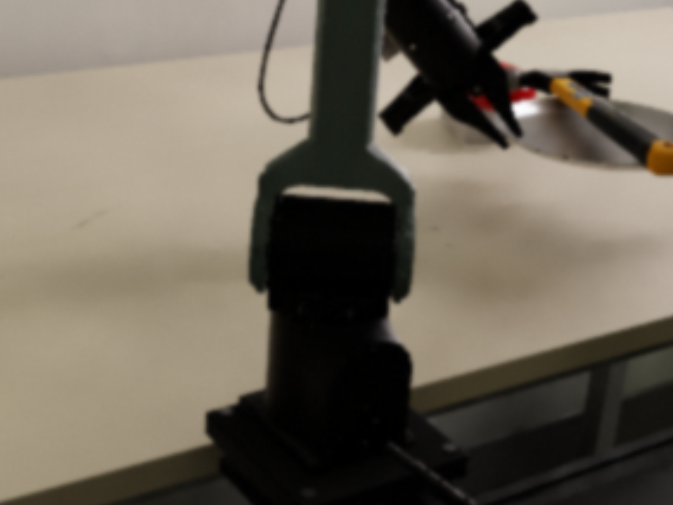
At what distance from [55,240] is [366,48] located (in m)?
0.450

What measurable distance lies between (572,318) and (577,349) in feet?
0.124

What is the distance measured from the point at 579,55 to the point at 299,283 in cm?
101.3

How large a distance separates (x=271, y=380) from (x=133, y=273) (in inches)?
11.70

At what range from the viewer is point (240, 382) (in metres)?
1.041

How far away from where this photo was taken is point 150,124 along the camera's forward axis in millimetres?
1471

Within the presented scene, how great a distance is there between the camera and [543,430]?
2.258 metres

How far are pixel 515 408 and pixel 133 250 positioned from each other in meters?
1.120

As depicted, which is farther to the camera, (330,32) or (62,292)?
(62,292)

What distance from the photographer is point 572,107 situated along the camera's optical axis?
134.7 cm

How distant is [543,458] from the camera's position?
2287 millimetres

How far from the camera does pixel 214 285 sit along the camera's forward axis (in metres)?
1.171

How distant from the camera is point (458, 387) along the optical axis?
42.41 inches

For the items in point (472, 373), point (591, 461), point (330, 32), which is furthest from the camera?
point (472, 373)

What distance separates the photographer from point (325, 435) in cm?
87.8

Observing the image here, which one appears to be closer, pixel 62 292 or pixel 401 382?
pixel 401 382

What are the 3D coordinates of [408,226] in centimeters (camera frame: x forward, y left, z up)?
(86.6, -4.3, 1.6)

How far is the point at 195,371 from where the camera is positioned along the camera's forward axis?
105.1 centimetres

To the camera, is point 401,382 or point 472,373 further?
point 472,373

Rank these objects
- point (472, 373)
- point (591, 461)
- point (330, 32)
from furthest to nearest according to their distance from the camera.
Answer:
point (472, 373), point (591, 461), point (330, 32)

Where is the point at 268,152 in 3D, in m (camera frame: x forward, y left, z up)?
(1.428, 0.065, 0.097)

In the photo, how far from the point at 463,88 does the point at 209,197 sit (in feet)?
0.841

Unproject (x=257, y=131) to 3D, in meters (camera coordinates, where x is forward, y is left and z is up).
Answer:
(1.477, 0.079, 0.121)
